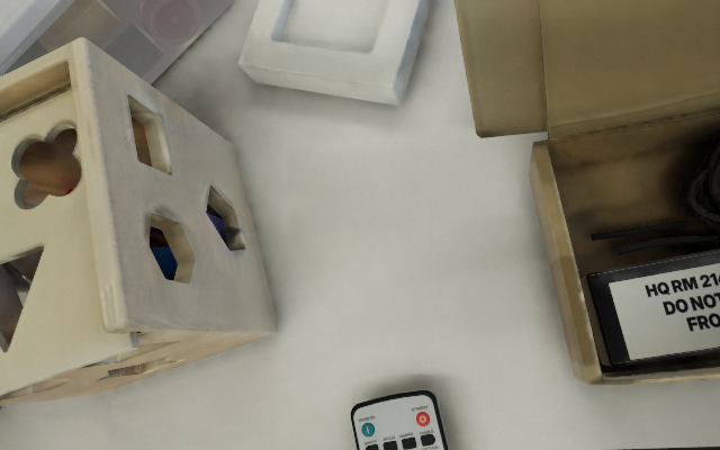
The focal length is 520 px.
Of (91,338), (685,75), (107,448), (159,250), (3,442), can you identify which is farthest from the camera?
(3,442)

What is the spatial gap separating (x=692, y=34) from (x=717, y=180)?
7.2cm

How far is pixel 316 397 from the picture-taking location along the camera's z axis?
0.32 meters

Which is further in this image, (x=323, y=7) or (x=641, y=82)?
(x=323, y=7)

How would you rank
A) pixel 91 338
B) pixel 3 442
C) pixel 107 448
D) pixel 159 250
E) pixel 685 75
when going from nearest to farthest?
1. pixel 91 338
2. pixel 685 75
3. pixel 159 250
4. pixel 107 448
5. pixel 3 442

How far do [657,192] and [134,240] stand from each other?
27.1cm

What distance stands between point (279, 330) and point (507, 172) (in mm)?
173

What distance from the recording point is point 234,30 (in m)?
0.40

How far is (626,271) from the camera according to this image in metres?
0.26

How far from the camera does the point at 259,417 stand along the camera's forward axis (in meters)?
0.32

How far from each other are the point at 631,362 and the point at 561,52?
0.492ft

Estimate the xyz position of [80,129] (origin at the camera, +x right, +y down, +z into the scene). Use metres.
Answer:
(-0.122, -0.042, 0.228)

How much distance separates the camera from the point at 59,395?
1.017ft

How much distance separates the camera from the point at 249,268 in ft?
1.06

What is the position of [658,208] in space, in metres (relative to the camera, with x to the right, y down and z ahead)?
(0.164, -0.009, 0.286)

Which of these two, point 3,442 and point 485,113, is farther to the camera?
point 3,442

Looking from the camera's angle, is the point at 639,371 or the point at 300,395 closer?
the point at 639,371

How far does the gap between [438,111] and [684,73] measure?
0.452 feet

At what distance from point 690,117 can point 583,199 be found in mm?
67

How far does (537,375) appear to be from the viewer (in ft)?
0.94

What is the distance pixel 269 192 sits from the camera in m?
0.36

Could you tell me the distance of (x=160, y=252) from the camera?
31.1 cm

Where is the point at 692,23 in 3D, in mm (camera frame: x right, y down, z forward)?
(145, -88, 227)
